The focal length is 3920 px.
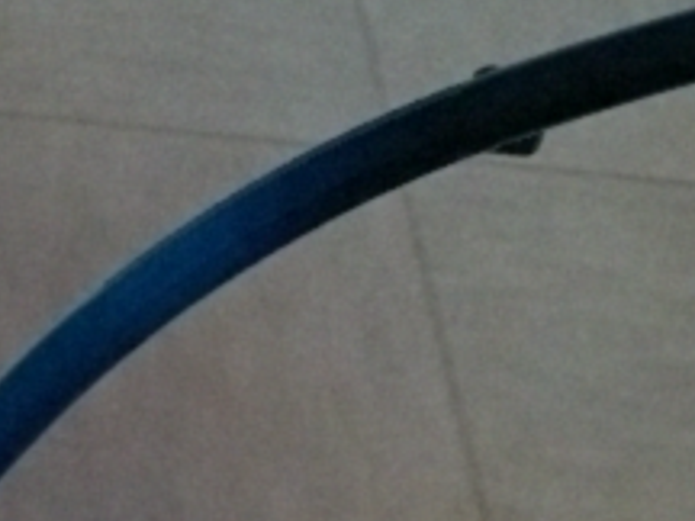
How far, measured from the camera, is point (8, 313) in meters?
1.359

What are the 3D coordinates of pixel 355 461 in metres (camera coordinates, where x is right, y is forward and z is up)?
(0.003, 1.344, -0.069)

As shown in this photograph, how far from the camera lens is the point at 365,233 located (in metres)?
1.444

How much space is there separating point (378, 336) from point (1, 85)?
0.178 meters

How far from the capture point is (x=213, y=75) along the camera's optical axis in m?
1.496

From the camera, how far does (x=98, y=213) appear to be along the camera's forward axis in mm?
1414

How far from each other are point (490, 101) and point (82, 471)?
0.966 metres

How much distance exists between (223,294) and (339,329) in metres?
0.043

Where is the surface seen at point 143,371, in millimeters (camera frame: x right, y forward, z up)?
(-71, 1353, -38)

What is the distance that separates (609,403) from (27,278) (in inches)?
8.36

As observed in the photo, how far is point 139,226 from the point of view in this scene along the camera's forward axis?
4.640 feet

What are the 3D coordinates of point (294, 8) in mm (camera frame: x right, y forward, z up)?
(-21, 1544, 99)

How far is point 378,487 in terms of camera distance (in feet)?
4.387

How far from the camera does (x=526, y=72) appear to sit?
1.148ft

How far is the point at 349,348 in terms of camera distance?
139.0cm

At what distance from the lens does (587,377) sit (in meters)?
1.410
